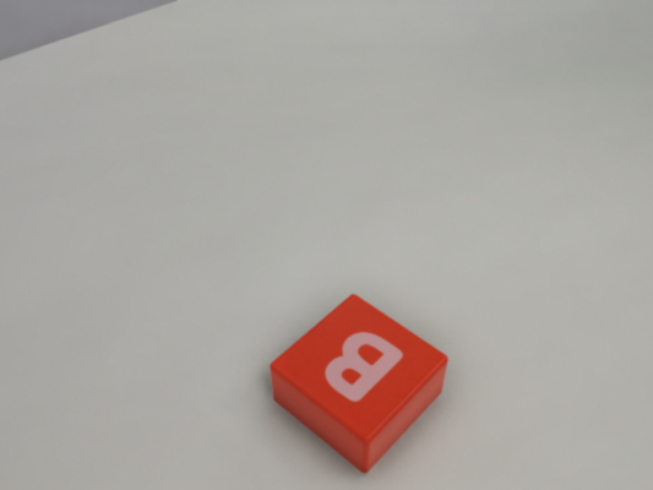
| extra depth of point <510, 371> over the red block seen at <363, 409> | 25 millimeters |
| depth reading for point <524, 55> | 285 millimeters |
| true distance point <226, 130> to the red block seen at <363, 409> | 131 millimeters |
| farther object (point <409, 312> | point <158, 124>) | point <158, 124> |
